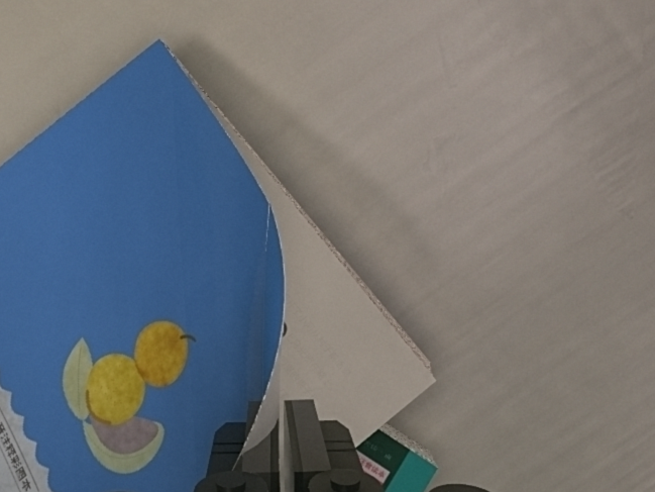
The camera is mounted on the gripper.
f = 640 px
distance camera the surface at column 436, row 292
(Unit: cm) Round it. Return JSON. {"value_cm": 24}
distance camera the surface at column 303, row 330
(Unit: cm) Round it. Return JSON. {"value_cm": 21}
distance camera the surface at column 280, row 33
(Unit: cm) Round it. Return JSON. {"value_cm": 22}
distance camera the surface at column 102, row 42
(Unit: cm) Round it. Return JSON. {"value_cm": 22}
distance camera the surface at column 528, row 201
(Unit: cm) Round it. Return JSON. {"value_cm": 24}
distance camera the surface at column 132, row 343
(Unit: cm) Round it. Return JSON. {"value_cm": 18}
